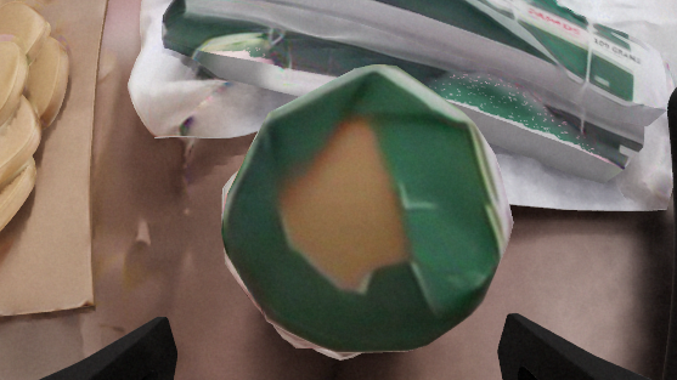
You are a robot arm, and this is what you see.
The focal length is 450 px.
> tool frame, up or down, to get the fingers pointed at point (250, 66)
up
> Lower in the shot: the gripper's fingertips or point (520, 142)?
the gripper's fingertips
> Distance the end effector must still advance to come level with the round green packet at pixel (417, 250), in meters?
~0.033 meters
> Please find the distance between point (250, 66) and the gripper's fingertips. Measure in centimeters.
~22.1 centimeters
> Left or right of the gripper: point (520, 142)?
right
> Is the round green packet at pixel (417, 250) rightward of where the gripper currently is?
yes
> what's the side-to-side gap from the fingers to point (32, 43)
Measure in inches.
9.6 inches to the left
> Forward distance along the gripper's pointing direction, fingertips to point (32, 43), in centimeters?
~23.7 centimeters
